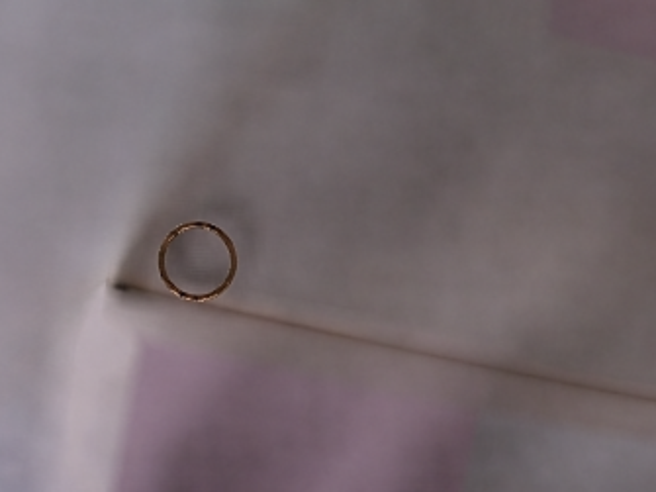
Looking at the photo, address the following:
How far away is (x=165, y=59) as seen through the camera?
0.116 m

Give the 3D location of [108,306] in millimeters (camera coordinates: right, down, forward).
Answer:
(-35, 10, 117)

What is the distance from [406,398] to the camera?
0.392 feet

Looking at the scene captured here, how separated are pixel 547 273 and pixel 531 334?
10mm

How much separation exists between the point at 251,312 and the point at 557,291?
5.0cm

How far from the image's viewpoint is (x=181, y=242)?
0.384ft

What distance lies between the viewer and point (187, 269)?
0.385 feet

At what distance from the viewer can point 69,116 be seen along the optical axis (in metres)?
0.115

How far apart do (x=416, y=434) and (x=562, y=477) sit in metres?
0.028

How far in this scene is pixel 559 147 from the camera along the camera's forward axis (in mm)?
119

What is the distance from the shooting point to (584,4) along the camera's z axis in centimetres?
11.9

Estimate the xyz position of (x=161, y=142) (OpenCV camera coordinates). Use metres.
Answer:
(-0.026, -0.016, 0.116)

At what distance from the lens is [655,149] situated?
0.393ft

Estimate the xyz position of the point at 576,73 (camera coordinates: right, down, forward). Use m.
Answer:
(0.042, -0.029, 0.119)

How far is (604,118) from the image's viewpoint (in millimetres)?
119

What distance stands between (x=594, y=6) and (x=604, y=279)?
0.152 feet
